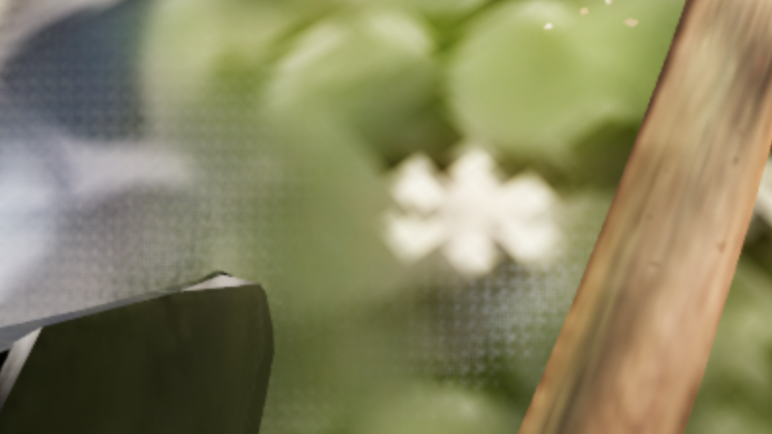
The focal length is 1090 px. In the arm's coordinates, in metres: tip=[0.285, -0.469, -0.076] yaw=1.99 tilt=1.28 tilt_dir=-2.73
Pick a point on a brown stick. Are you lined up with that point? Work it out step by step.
Brown stick: at (676, 212)
Spot straight below the gripper: (572, 355)
Error right in the picture ≈ 0.014 m
Error up in the picture ≈ 0.020 m
Picture right, in the arm's axes = (cos(yaw), sin(yaw)) = (cos(1.99), sin(1.99)) = (-0.407, 0.913)
Picture up, in the arm's axes = (-sin(yaw), cos(yaw)) = (-0.913, -0.407)
Move = error right * picture right + error up * picture up = 0.014 * (-0.407, 0.913) + 0.020 * (-0.913, -0.407) = (-0.024, 0.005) m
Target = tip + move = (0.285, -0.469) + (-0.024, 0.005) = (0.261, -0.464) m
Distance to move = sqrt((-0.024)^2 + 0.005^2) = 0.025 m
Lined up (within 0.02 m)? 0.025 >= 0.02, so no
